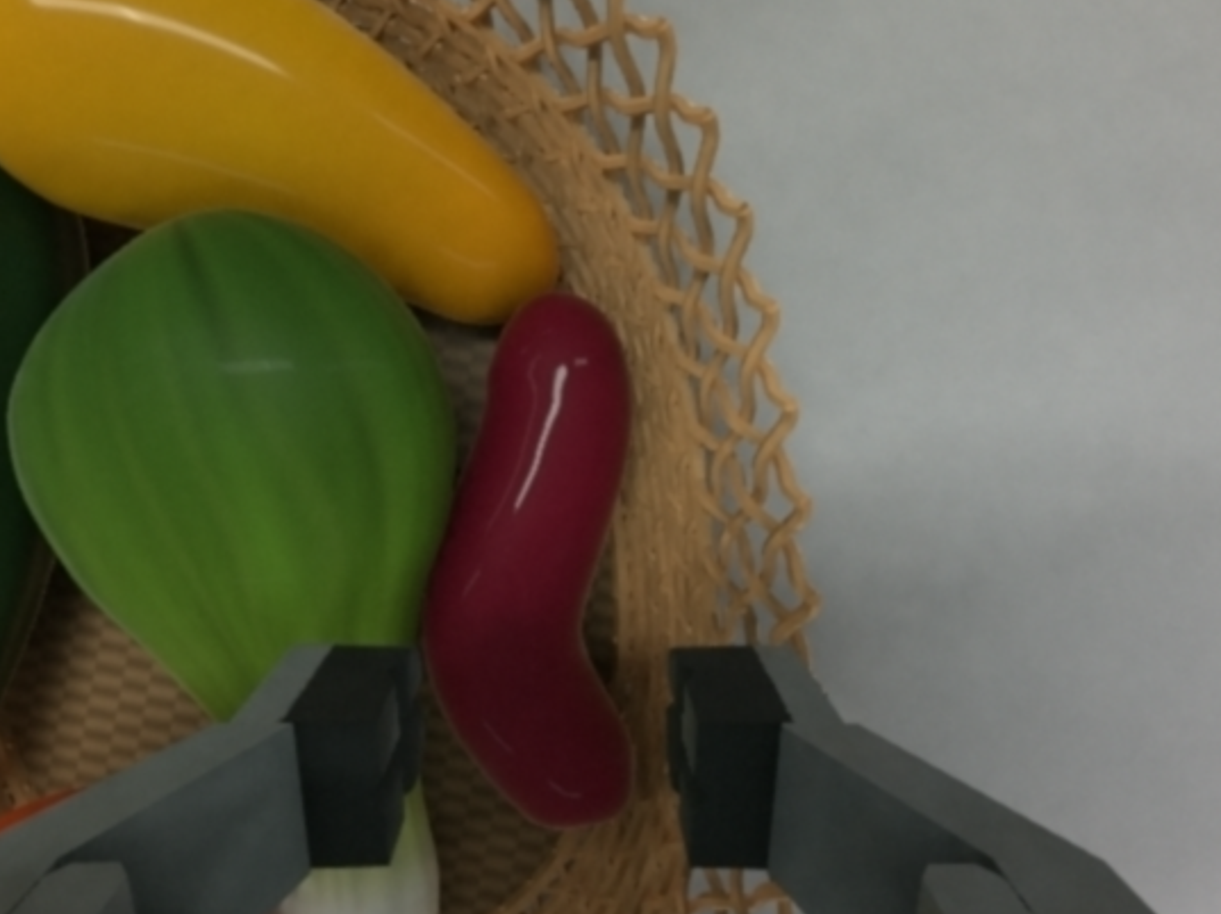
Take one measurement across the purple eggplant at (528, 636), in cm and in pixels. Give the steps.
Real size ≈ 11.4 cm
Edges: (528, 300), (528, 818)
Size in pixels = 818 - 300 = 518 px
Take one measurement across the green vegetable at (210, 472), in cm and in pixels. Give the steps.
Real size ≈ 8.2 cm
Edges: (54, 551), (438, 359)
Size in pixels = sqrt((438 - 54)^2 + (551 - 359)^2) = 429 px
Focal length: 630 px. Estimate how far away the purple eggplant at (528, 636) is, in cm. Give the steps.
Depth = focal length * real size / size in pixels = 630 * 11.4 / 518 = 13.9 cm
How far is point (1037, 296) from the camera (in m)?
0.17
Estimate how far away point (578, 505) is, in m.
0.13
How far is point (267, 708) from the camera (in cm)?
6.3
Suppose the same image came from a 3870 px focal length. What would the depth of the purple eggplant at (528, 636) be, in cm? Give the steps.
Depth = focal length * real size / size in pixels = 3870 * 11.4 / 518 = 85.2 cm
